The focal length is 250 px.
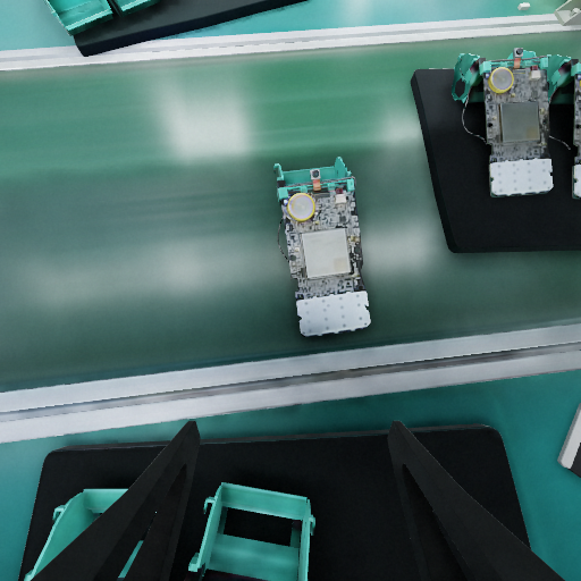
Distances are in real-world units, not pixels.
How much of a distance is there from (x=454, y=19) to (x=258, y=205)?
1.389 feet

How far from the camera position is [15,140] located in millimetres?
301

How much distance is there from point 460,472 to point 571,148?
1.207 ft

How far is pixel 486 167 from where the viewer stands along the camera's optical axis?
279 millimetres

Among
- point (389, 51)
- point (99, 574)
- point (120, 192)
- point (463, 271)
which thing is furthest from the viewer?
point (389, 51)

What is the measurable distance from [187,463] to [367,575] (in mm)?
173

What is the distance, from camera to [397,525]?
18.2 centimetres

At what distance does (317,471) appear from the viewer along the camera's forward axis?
0.192 meters

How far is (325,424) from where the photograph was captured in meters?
0.212

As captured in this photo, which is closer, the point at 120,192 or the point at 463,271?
the point at 463,271

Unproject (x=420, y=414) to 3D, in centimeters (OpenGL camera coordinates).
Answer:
(11.0, -10.5, -21.5)

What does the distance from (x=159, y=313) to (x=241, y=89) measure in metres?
0.303

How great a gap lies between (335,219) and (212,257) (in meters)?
0.127

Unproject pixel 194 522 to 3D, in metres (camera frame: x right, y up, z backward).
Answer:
(-0.069, -0.167, -0.182)

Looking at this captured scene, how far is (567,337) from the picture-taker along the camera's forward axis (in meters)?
0.231

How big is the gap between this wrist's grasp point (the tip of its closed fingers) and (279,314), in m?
0.133

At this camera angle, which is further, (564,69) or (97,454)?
(564,69)

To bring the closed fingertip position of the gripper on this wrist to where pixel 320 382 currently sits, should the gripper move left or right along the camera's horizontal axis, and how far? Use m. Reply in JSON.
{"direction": "right", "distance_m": 0.024}

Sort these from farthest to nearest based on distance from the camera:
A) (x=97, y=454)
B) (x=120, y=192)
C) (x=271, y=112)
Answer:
(x=271, y=112), (x=120, y=192), (x=97, y=454)

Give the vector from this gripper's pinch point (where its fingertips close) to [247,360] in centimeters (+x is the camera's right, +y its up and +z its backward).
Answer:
(-4.0, -0.1, -11.5)

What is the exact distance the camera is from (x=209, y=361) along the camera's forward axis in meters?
0.227

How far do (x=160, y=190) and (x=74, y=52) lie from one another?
0.267 meters

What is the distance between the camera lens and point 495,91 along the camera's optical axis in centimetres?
26.0

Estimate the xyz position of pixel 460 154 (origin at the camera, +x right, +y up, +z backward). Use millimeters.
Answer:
(190, 152, -284)

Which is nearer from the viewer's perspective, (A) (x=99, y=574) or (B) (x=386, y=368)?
(A) (x=99, y=574)

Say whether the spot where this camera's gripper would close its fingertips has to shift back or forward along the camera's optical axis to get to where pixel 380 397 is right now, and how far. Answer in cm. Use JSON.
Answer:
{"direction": "forward", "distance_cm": 10.6}

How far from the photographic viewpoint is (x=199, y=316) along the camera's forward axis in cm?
23.9
